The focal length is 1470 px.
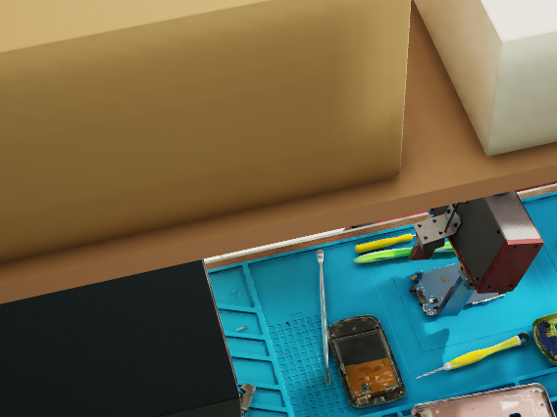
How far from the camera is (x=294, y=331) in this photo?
60.44 inches

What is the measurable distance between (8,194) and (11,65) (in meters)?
0.089

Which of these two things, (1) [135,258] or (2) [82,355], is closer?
(1) [135,258]

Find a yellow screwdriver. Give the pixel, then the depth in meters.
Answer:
(497, 347), 1.504 meters

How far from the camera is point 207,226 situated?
791 millimetres

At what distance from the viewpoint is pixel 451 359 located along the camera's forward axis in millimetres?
1508

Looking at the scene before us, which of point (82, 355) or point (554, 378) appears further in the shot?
point (554, 378)

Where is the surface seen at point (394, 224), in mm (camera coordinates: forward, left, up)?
(1623, -129, -18)

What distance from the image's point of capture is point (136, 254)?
781mm

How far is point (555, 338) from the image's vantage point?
4.956 ft

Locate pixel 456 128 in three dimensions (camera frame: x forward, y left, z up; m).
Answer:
(0.832, -0.101, 0.045)

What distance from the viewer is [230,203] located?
790mm

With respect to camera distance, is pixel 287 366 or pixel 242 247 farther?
pixel 287 366

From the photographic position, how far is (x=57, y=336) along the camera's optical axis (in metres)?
1.099

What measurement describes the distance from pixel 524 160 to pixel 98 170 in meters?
0.239

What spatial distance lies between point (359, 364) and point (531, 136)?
0.718 meters

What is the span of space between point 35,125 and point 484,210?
77.6 centimetres

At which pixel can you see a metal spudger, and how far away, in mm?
(323, 302), 1549 mm

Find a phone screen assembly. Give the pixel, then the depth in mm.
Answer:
(365, 377), 1490 mm

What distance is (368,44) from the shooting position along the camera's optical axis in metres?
0.723
